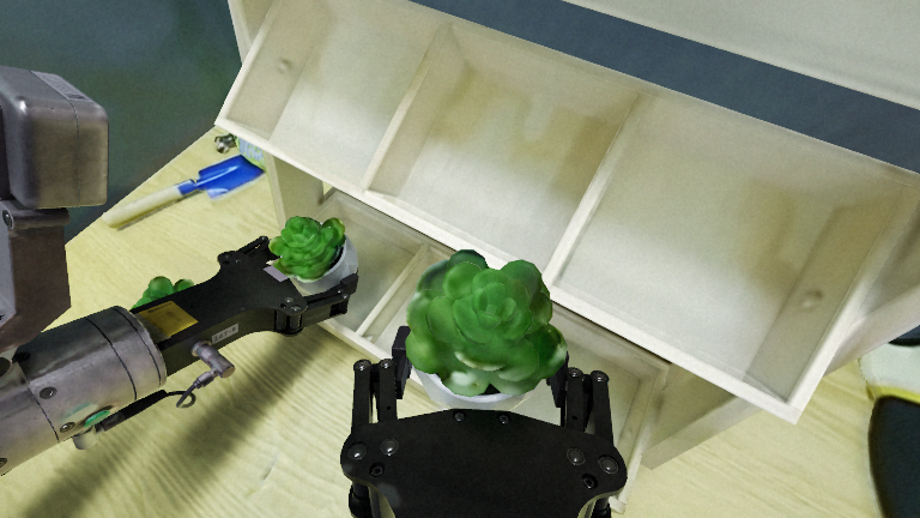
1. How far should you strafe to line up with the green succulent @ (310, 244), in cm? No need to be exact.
left 13
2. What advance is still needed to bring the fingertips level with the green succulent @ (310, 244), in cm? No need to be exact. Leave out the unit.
12
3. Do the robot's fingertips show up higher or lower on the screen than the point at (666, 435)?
higher
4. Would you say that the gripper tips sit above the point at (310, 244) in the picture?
no
